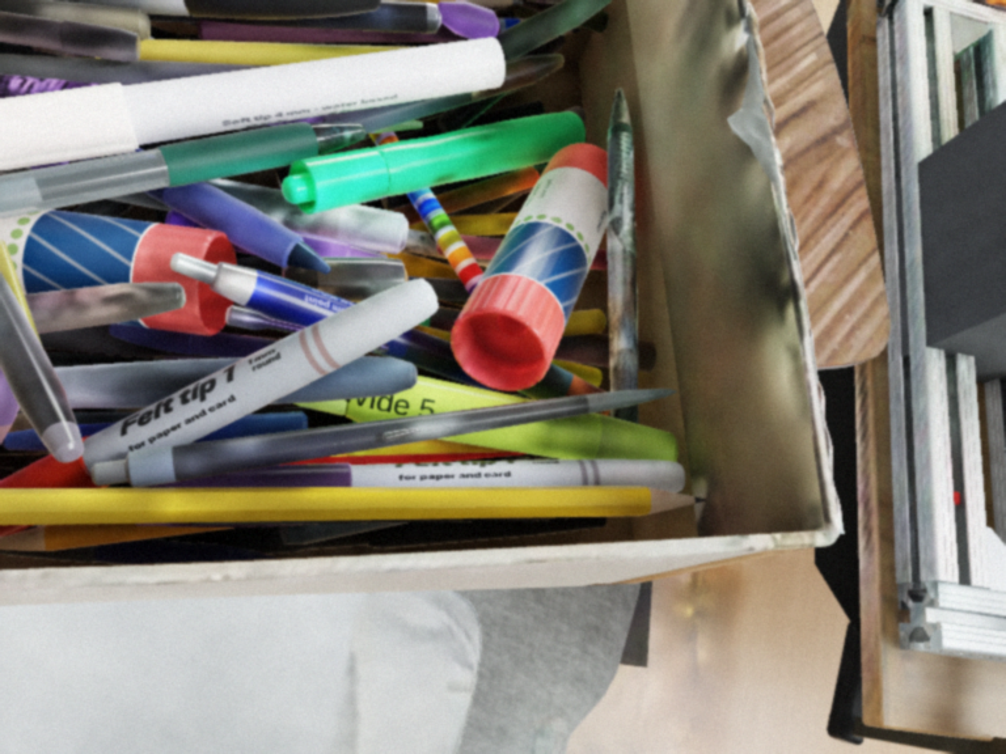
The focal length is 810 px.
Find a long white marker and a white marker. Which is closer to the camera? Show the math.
Long white marker: at (184, 117), depth ≈ 20.6 cm
White marker: at (308, 352), depth ≈ 17.5 cm
Comparison: 17.5 < 20.6
Closer to the camera: white marker
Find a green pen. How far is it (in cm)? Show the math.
Pixel: (91, 176)
Edge pixels: (177, 142), (185, 184)
Apparent span = √((185 − 177)² + (184 − 142)²) = 43 px
Actual span ≈ 1.0 cm
Distance = focal length × actual span / apparent span = 810 × 1.0 / 43 = 18.8 cm
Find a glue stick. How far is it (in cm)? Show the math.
Pixel: (566, 238)
Edge pixels: (491, 259), (577, 296)
Apparent span = √((577 − 491)² + (296 − 259)²) = 94 px
Actual span ≈ 2.5 cm
Distance = focal length × actual span / apparent span = 810 × 2.5 / 94 = 21.5 cm
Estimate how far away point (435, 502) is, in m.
0.19
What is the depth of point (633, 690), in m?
1.21
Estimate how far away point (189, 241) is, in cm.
19.9
